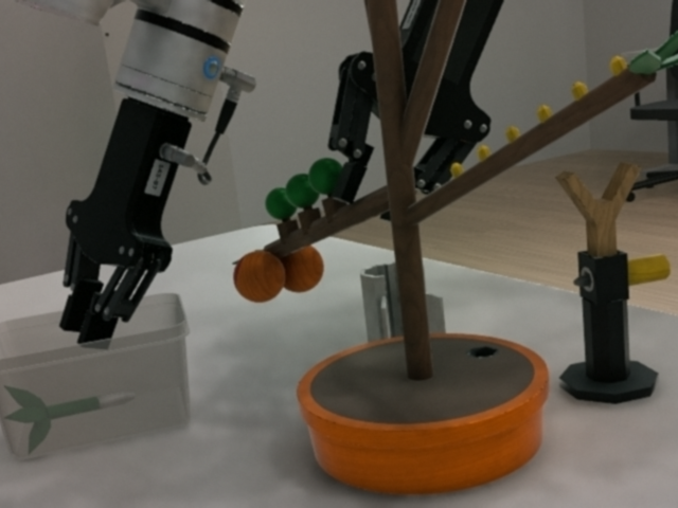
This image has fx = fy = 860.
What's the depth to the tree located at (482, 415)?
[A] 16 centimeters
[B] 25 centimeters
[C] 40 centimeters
[C] 40 centimeters
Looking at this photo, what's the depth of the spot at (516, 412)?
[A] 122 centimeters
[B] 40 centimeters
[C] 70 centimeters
[B] 40 centimeters
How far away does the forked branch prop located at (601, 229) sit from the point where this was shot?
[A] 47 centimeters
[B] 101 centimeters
[A] 47 centimeters
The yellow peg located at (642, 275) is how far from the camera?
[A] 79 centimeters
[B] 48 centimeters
[B] 48 centimeters
